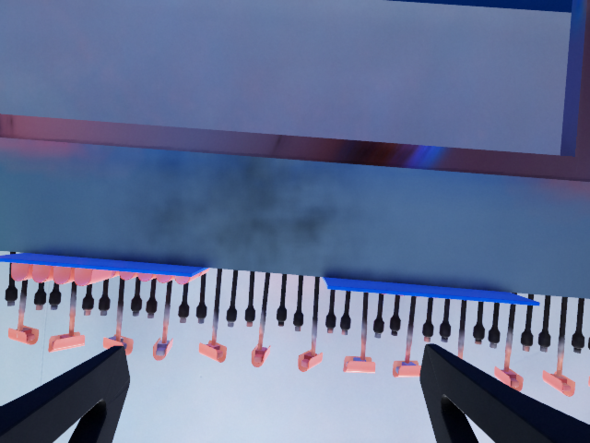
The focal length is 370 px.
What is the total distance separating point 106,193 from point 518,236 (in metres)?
0.76

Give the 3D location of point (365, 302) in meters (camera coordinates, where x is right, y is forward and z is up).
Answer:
(0.169, 0.886, -0.193)

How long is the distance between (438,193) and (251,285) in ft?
1.55

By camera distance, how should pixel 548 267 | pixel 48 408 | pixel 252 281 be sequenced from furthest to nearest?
pixel 252 281 → pixel 548 267 → pixel 48 408

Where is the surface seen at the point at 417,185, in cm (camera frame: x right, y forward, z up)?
(22.3, 67.4, 6.6)

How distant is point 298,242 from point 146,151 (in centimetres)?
32.7

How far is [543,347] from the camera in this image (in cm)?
87.8

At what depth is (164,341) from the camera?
2.932 ft

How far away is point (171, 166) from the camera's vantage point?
0.68 metres

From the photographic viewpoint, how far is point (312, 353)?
89.0 cm

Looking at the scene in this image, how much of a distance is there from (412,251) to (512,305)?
396 mm

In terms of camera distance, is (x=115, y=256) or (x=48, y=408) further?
(x=115, y=256)

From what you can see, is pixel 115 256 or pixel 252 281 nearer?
pixel 115 256

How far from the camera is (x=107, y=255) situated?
2.248 feet

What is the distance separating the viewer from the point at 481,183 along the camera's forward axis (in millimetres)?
672

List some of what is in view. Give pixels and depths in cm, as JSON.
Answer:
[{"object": "salmon-pink shell", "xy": [407, 370], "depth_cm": 87.2}, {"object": "blue tray board", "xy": [172, 269], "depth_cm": 62.4}]

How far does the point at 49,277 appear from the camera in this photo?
0.62 metres

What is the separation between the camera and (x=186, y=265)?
682mm
